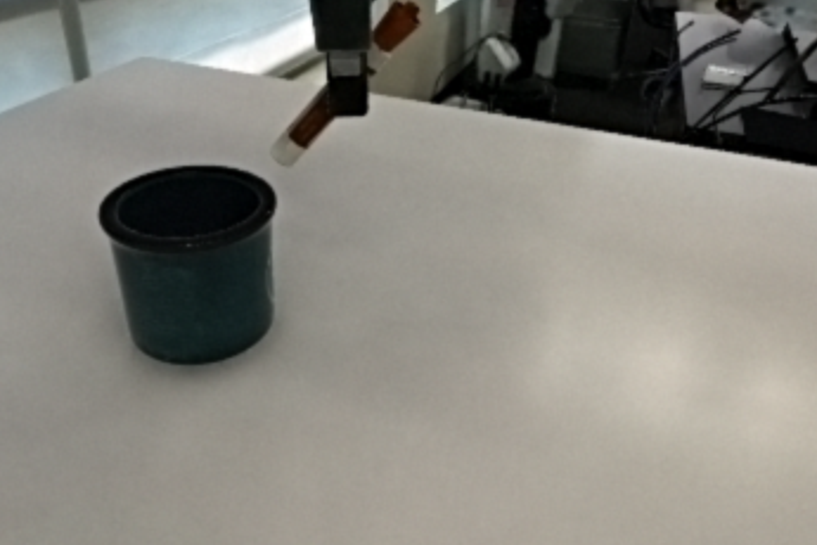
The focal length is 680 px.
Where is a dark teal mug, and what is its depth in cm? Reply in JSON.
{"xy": [193, 231], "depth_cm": 47.1}
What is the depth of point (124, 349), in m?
0.432
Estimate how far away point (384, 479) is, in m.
0.353
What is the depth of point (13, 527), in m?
0.321
